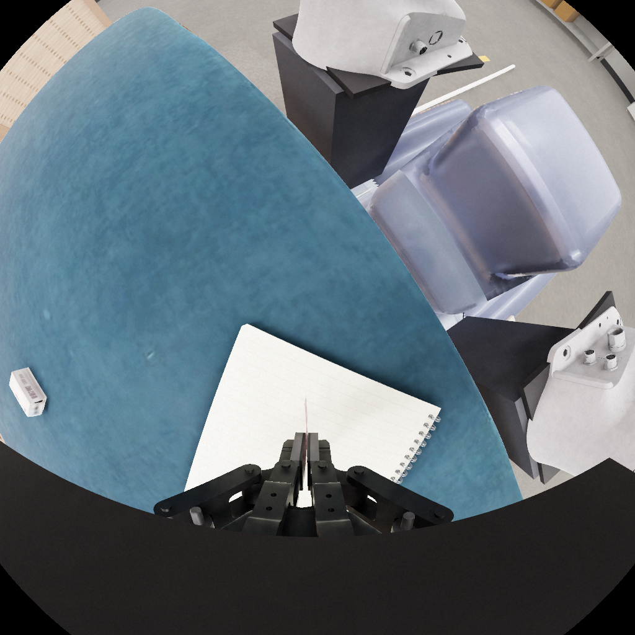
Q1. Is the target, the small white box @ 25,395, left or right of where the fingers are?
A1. left

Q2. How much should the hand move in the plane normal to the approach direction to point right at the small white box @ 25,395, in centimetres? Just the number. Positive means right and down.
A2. [-35.9, 1.4]

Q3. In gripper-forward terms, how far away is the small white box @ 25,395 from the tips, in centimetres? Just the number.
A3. 3.0

